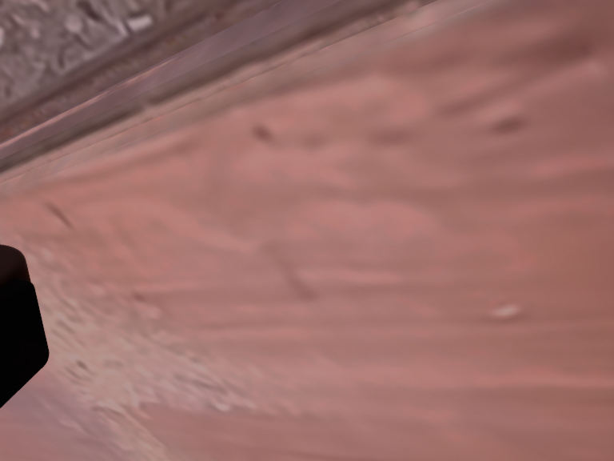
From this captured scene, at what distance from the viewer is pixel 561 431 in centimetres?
22.5

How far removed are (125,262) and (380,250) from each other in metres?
0.115

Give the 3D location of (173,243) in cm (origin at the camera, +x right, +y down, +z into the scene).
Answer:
(-4.6, 0.5, 24.8)

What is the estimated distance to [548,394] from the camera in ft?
0.704

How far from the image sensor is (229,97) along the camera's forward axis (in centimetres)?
19.2

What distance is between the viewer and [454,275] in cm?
19.5

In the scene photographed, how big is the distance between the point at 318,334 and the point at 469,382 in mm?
53

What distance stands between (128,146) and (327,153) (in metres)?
0.070

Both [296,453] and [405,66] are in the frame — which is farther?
[296,453]

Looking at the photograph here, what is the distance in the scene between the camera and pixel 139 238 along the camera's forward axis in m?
0.256

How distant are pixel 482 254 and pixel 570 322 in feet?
0.098

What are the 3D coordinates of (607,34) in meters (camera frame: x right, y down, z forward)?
(0.054, -0.035, 0.130)

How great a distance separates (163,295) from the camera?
0.279m

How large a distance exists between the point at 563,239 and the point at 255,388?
0.168 meters

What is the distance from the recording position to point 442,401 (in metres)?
0.244

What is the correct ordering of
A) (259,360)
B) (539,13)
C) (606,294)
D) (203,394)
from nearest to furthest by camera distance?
(539,13) < (606,294) < (259,360) < (203,394)

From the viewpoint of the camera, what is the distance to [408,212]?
0.609 feet

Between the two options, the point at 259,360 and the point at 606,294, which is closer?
the point at 606,294

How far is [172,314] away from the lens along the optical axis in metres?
0.287

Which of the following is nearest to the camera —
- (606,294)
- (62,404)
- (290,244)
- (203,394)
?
(606,294)

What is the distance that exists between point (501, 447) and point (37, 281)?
20.8 cm

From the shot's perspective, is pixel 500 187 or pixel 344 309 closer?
pixel 500 187

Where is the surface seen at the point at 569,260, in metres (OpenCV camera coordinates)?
(0.063, 0.007, 0.173)
